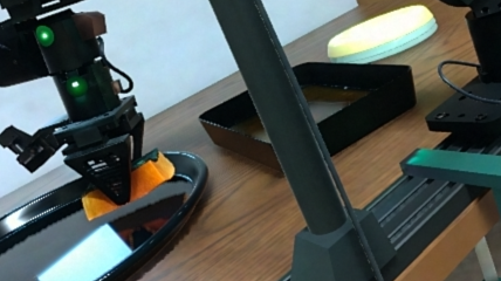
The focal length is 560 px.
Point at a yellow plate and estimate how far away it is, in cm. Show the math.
Position in the image: (344, 45)
Edges: (327, 51), (429, 10)
Apparent size = √((429 - 327)² + (51 - 10)²) = 110 px
Actual size ≈ 17.5 cm
Depth = focal length · actual size / apparent size = 560 · 17.5 / 110 = 89.1 cm
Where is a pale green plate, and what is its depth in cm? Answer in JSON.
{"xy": [410, 38], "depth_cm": 85.6}
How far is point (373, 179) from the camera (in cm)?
49.3
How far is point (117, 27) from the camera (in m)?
1.050
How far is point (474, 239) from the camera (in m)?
0.398
